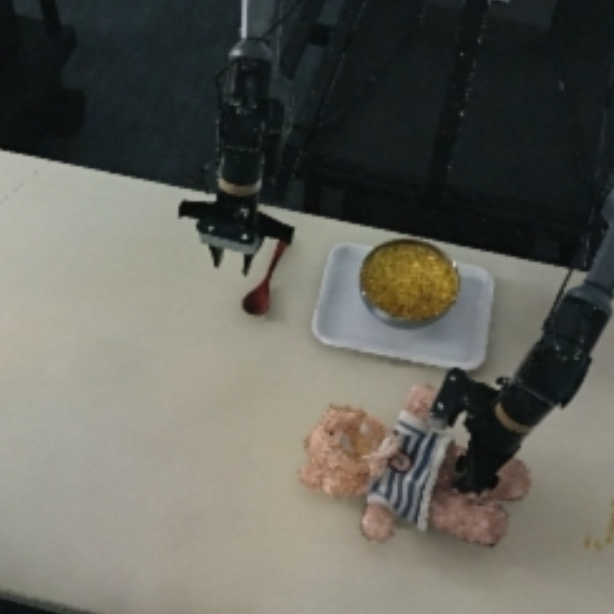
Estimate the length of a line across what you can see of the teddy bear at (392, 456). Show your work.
True span ≈ 29.7 cm
Opposite edges: (329, 402), (495, 543)
Span in the image = √((495 − 329)² + (543 − 402)²) = 218 px
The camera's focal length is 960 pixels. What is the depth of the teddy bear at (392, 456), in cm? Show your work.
Distance = focal length × true span / span in the image = 960 × 29.7 / 218 = 130.8 cm
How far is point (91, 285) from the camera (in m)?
1.49
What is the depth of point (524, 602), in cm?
123.2
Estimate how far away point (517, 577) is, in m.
1.25
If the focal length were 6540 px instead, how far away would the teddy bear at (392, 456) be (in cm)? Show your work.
Distance = focal length × true span / span in the image = 6540 × 29.7 / 218 = 891.0 cm
